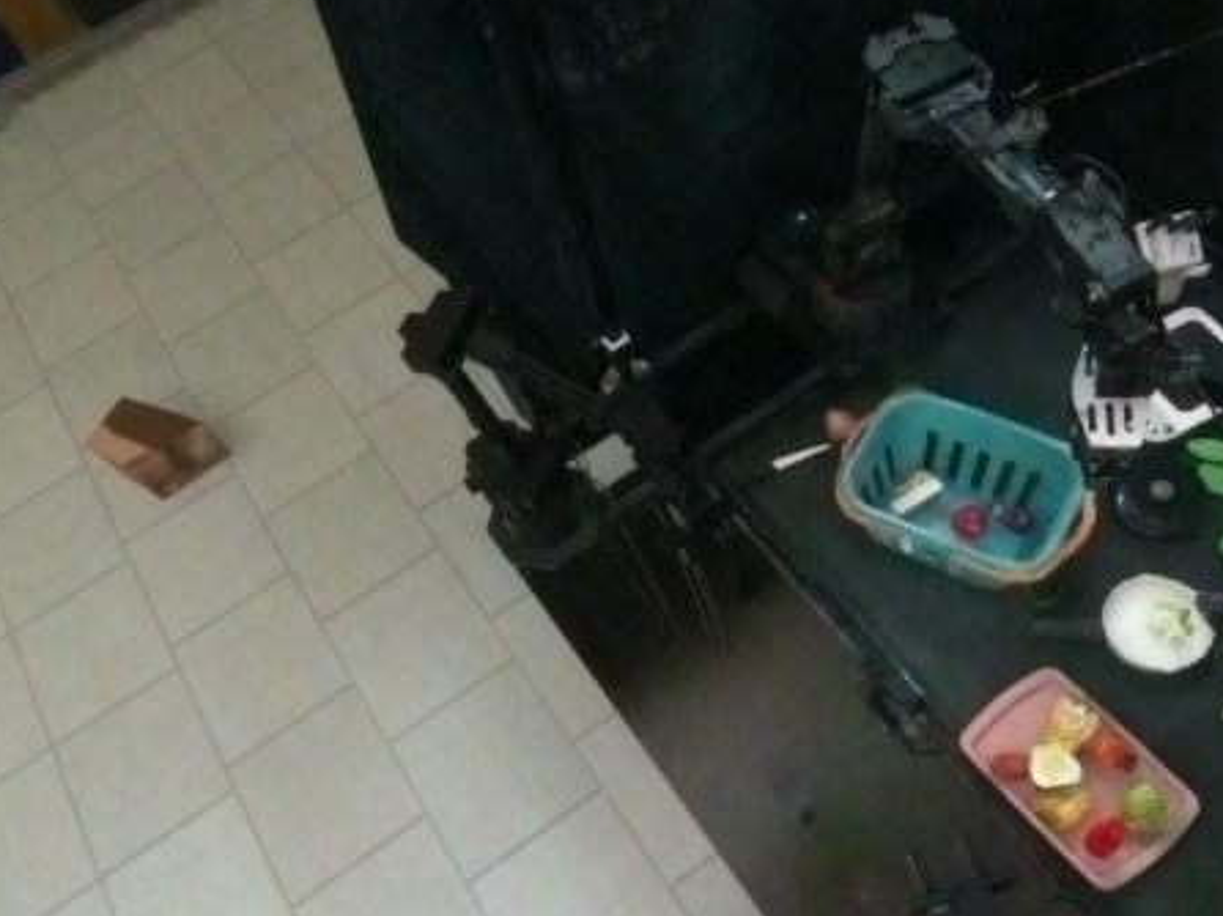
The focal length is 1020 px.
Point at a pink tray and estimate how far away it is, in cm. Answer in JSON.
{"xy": [1015, 730], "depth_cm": 114.9}
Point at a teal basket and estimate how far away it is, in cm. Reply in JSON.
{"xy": [1029, 451], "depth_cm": 119.2}
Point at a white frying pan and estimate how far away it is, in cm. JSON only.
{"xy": [1128, 601], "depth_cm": 119.6}
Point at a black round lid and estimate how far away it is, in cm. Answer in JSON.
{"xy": [1185, 503], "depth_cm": 122.5}
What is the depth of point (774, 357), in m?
1.450
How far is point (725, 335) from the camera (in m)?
1.482
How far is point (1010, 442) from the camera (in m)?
1.200
